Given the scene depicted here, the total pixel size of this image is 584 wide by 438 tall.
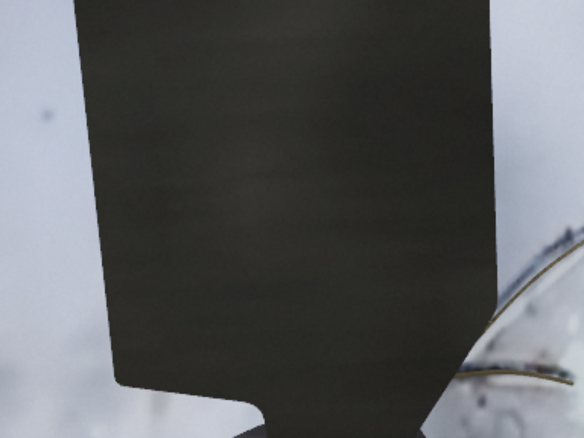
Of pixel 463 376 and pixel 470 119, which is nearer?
pixel 470 119

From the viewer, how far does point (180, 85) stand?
0.124 m

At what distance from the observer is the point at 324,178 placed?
0.410 ft

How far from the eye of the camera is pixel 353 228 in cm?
12.6

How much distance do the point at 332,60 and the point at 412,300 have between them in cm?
3.3

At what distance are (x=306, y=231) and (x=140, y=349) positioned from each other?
0.028 metres

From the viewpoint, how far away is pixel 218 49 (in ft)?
0.404

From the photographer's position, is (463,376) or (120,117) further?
(463,376)

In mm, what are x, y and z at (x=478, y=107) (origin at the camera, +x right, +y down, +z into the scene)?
(24, -14, 122)

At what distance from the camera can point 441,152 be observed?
0.123 metres

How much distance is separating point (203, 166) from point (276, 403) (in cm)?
3.4

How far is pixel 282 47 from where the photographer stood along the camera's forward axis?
0.122 m

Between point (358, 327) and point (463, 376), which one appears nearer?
point (358, 327)

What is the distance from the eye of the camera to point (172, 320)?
0.425ft

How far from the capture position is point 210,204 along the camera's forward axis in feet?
0.415

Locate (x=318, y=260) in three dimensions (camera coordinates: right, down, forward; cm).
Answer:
(0.4, 0.6, 12.7)

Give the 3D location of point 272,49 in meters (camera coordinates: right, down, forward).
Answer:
(-0.002, -0.022, 0.123)

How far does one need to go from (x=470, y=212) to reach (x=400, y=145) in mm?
13

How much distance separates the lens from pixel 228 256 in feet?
0.419
